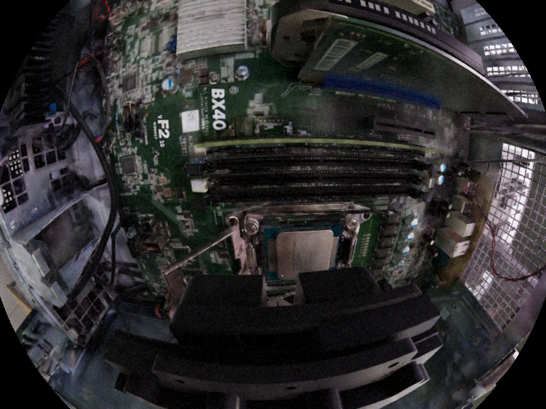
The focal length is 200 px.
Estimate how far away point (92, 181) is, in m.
0.12
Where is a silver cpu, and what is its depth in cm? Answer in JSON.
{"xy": [291, 256], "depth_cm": 13.4}
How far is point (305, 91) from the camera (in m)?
0.10
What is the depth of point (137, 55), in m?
0.08
